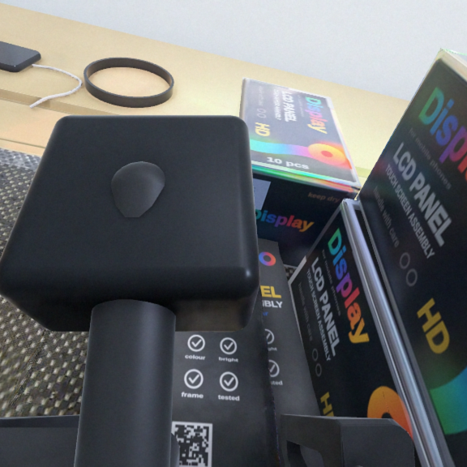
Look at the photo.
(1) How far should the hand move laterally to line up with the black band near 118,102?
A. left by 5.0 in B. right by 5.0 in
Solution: A
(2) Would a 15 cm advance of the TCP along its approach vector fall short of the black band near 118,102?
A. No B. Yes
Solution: B
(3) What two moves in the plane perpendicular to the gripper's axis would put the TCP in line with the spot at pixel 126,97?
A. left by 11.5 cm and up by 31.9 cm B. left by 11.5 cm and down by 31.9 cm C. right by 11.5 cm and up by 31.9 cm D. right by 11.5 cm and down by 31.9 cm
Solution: A
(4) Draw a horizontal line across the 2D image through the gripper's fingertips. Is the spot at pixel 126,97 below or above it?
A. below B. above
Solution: B
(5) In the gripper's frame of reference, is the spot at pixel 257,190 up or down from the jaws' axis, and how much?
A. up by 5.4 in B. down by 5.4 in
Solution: A
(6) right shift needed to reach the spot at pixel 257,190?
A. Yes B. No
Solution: A
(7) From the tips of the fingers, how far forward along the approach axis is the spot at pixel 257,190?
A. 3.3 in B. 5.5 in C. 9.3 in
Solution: A
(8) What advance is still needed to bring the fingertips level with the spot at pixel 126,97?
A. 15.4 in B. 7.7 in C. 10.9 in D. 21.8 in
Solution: C
